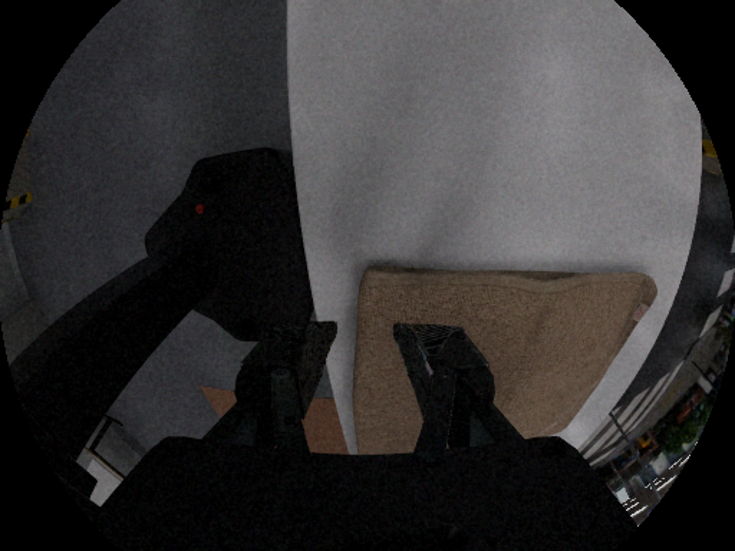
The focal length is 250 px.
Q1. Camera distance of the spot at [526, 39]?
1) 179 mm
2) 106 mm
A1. 2

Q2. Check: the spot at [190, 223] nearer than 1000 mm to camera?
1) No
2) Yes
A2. 2

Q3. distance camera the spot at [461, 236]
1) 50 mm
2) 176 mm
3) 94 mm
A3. 2

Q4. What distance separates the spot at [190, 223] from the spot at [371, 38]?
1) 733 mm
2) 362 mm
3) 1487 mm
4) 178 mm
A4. 1

